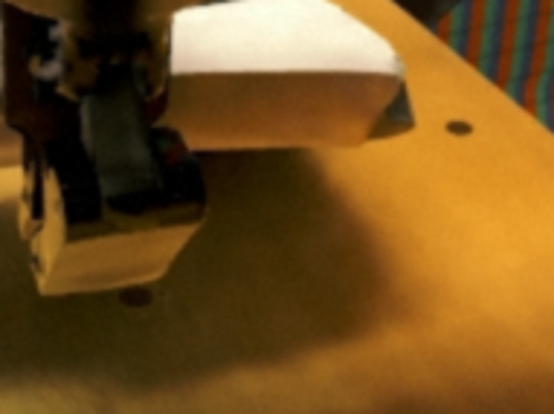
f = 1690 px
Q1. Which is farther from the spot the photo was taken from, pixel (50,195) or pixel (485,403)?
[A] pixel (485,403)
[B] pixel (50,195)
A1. A

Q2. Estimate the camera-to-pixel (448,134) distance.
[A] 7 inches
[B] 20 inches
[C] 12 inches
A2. B

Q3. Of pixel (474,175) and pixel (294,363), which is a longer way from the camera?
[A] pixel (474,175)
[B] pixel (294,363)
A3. A

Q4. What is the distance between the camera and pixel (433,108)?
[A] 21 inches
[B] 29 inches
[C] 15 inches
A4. A

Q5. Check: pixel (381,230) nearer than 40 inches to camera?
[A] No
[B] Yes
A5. B

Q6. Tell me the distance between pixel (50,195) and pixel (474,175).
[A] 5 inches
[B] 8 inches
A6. B

